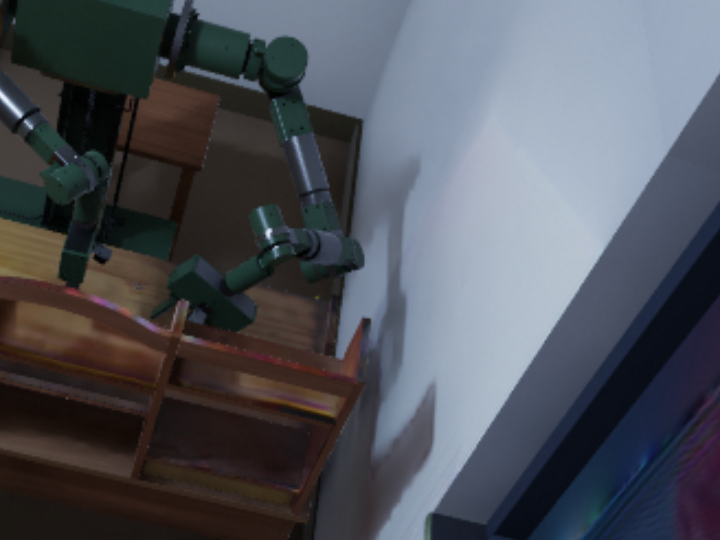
distance camera to the surface at (200,45) ... 2.23 meters
closer to viewer the surface at (64,71) vs the surface at (20,106) ... the surface at (20,106)
the surface at (187,277) camera depth ... 2.04 meters
distance camera to the surface at (225,488) ... 2.07 meters
the surface at (196,477) depth estimate ... 2.05 meters
depth reading for the surface at (308,176) ... 2.31 meters
